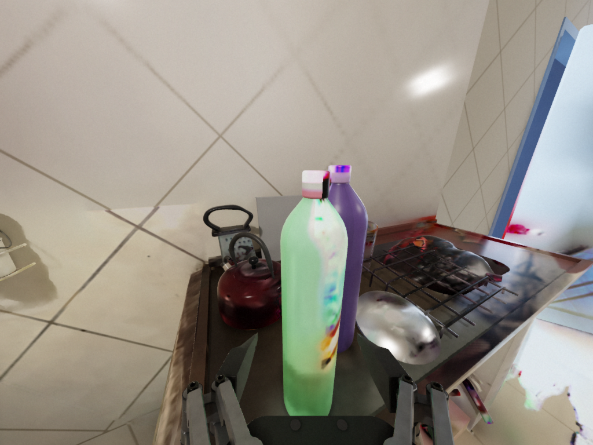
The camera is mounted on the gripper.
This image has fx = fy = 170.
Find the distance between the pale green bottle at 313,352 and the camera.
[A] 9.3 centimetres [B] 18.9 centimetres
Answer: B
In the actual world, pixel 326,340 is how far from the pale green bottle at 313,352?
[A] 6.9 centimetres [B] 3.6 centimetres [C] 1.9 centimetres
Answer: C
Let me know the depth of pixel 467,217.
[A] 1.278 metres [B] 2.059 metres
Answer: A
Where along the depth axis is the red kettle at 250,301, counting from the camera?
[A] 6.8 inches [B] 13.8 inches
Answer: B
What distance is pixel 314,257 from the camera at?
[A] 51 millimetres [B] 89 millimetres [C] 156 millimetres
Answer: C
